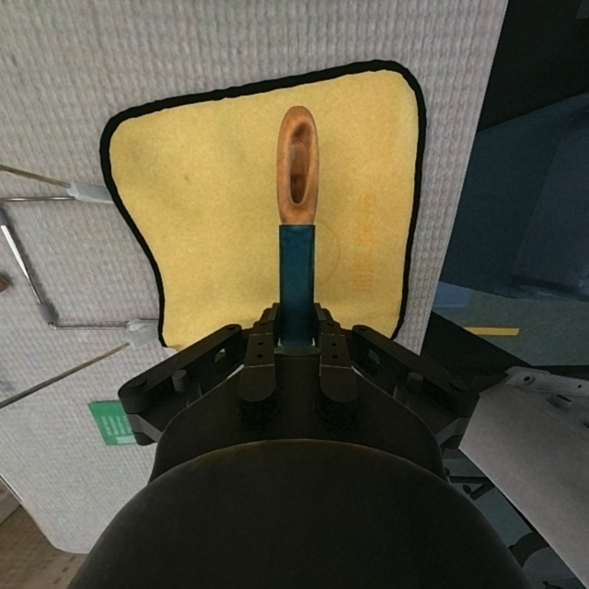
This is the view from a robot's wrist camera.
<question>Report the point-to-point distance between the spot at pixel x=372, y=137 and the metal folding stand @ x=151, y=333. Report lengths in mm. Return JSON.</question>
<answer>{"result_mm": 297}</answer>
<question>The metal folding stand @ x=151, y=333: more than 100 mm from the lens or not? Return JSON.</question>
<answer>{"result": true}</answer>
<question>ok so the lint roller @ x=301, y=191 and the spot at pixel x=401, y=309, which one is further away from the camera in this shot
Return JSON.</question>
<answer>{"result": "spot at pixel x=401, y=309"}</answer>
